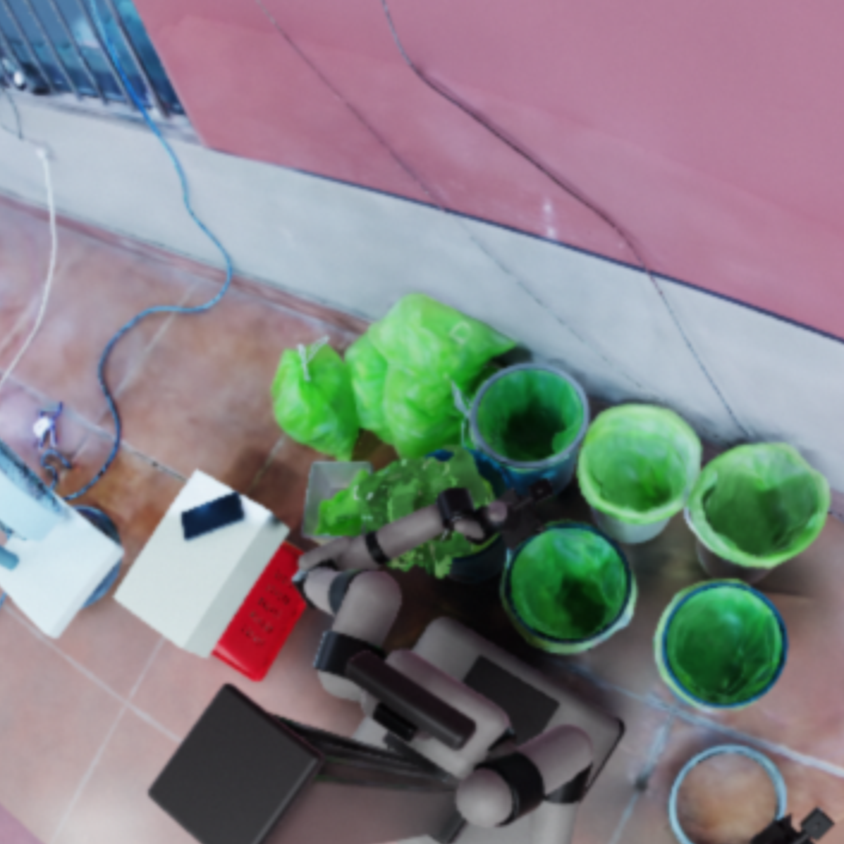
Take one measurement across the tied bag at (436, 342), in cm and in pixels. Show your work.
Actual span ≈ 26.8 cm
Opposite edges: (387, 311), (479, 370)
Span in pixels = √((479 − 387)² + (370 − 311)²) = 109 px
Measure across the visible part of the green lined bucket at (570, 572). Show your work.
Actual span ≈ 26.8 cm
Opposite edges: (514, 625), (621, 548)
Span in pixels = √((621 − 514)² + (625 − 548)²) = 132 px
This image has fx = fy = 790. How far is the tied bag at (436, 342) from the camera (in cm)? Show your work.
Depth = focal length × actual span / span in pixels = 790 × 26.8 / 109 = 194.2 cm
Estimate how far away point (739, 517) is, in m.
1.84
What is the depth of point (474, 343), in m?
1.85
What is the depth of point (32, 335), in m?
2.45
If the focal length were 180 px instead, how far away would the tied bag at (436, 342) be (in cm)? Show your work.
Depth = focal length × actual span / span in pixels = 180 × 26.8 / 109 = 44.3 cm
